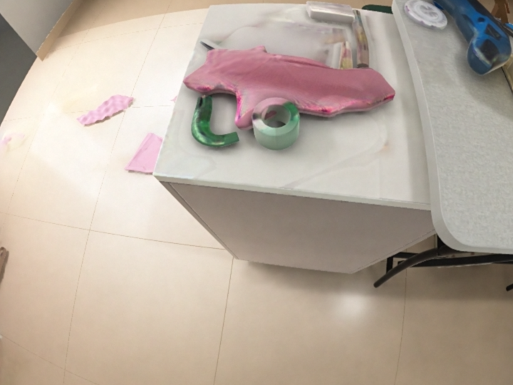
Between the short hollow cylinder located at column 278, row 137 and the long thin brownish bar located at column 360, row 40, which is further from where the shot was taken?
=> The long thin brownish bar.
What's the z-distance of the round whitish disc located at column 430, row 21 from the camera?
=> 29.0 centimeters.
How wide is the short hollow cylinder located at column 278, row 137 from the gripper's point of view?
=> 4.8 centimeters.
